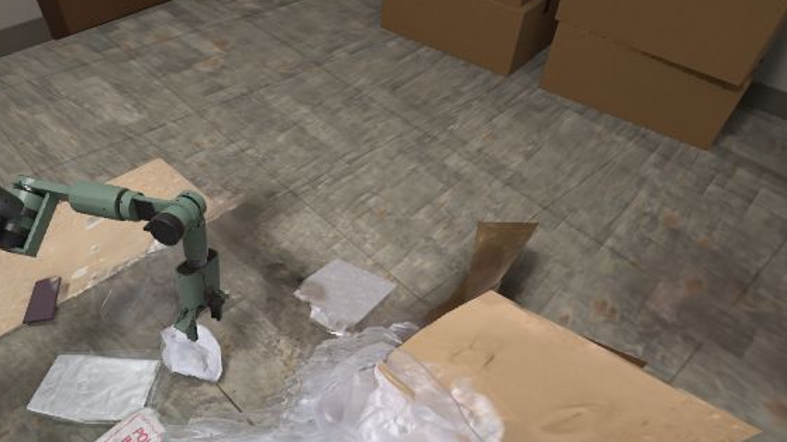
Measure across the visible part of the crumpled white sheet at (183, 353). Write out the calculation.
Actual size ≈ 14.2 cm
Opposite edges: (162, 355), (220, 351)
Size in pixels = √((220 − 162)² + (355 − 351)²) = 58 px
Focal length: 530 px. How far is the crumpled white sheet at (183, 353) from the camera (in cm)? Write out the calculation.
Depth = focal length × actual size ÷ size in pixels = 530 × 14.2 ÷ 58 = 129.8 cm
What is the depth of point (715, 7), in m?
1.724
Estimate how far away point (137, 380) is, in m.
1.251
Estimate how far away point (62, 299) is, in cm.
140.8
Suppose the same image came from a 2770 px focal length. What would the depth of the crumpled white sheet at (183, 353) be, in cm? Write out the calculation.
Depth = focal length × actual size ÷ size in pixels = 2770 × 14.2 ÷ 58 = 678.2 cm
